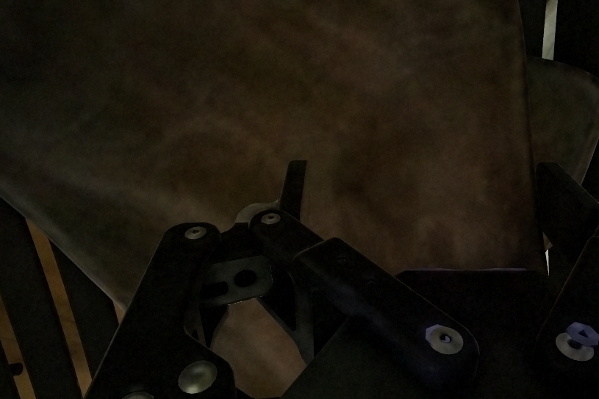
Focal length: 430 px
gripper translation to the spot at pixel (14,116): left: 167 mm, up: 17 mm and forward: 23 mm
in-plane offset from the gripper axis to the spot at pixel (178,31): left: 97 mm and up: 48 mm
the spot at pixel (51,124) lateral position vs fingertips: left: 154 mm
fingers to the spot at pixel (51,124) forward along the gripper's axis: 24 mm
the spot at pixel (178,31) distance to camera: 182 mm
